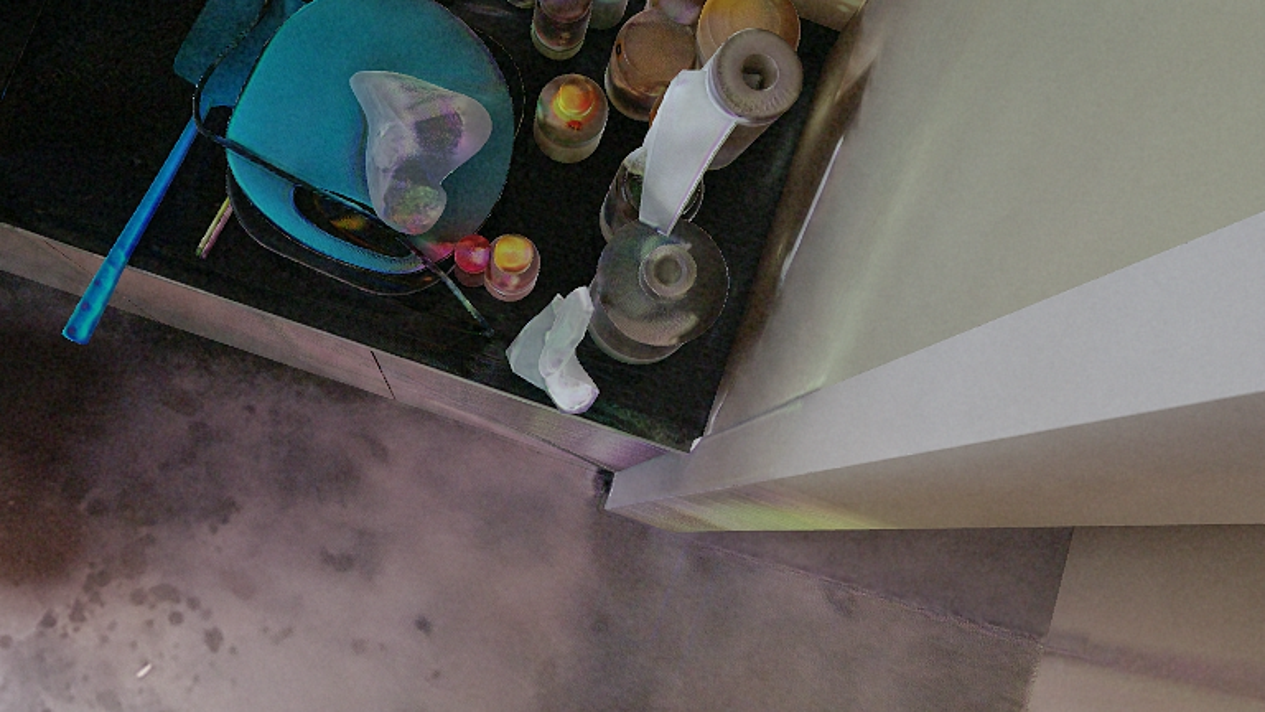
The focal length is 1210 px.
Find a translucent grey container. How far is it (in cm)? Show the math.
Pixel: (686, 290)
Edges: (596, 281), (727, 281)
Apparent span = 727 − 596 = 131 px
True span ≈ 14.9 cm
Depth = focal length × true span ÷ apparent span = 1210 × 14.9 ÷ 131 = 137.6 cm
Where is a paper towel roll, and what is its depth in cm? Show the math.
Pixel: (699, 109)
Edges: (642, 188), (783, 37)
Apparent span = √((783 − 642)² + (188 − 37)²) = 207 px
True span ≈ 22.0 cm
Depth = focal length × true span ÷ apparent span = 1210 × 22.0 ÷ 207 = 128.6 cm
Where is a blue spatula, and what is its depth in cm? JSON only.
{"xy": [112, 272], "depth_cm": 145.6}
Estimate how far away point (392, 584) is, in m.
2.213
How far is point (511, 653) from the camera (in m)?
2.226
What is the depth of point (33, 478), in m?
2.152
